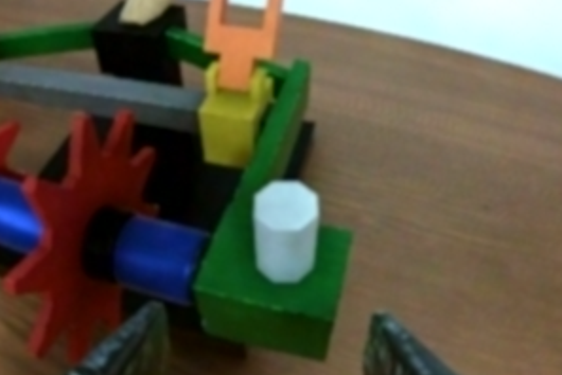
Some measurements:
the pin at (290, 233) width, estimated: 1.3 cm
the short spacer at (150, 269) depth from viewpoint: 12.7 cm
